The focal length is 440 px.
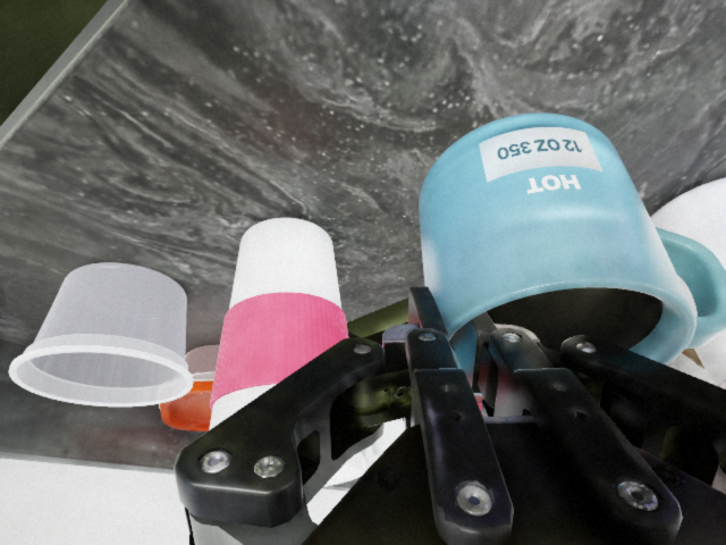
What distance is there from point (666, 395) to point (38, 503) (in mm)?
517

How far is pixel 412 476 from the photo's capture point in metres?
0.08

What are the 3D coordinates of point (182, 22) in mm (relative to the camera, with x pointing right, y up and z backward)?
(-79, 109, -193)

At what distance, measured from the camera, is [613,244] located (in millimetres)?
126

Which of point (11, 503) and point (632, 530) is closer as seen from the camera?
point (632, 530)

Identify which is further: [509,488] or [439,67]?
[439,67]

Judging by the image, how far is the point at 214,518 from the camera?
0.256 feet

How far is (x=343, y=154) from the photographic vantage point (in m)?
0.26

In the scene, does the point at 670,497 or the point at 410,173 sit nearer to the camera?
the point at 670,497

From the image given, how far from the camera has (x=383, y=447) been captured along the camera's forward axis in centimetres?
68.2

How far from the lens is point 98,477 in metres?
0.46

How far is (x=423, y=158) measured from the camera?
27.1 cm

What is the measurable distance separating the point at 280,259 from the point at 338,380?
0.607 feet

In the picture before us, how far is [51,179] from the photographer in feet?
0.85

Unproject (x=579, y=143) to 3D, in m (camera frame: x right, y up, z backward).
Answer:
(0.075, 0.044, -0.154)

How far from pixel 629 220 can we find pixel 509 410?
0.07 m

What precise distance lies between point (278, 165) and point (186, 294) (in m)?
0.17
